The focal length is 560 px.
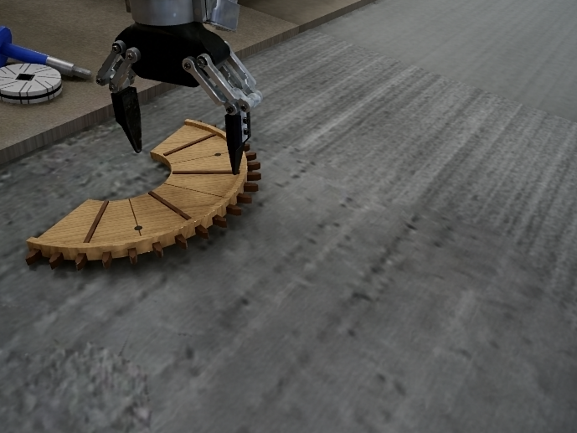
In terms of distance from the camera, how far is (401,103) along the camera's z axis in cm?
76.3

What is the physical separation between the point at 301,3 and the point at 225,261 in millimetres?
684

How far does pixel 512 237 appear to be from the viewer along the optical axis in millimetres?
554

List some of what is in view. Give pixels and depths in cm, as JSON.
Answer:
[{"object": "white millstone", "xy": [26, 77], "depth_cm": 63.1}]

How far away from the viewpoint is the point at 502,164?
0.665 metres

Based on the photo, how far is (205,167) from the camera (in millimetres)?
549

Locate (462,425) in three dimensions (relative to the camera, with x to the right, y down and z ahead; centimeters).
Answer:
(11.8, 14.1, 37.9)

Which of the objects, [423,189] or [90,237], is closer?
[90,237]

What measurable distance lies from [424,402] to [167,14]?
0.329 metres

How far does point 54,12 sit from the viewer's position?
2.706 ft

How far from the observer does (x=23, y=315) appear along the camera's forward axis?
40.6cm

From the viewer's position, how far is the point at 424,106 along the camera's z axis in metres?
0.764

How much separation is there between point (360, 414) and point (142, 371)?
0.150m

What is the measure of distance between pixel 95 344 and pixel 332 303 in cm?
18.2

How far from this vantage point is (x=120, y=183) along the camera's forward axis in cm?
54.2

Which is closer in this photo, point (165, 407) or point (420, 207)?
point (165, 407)

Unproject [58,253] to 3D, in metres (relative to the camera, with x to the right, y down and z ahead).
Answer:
(-0.181, 0.029, 0.442)
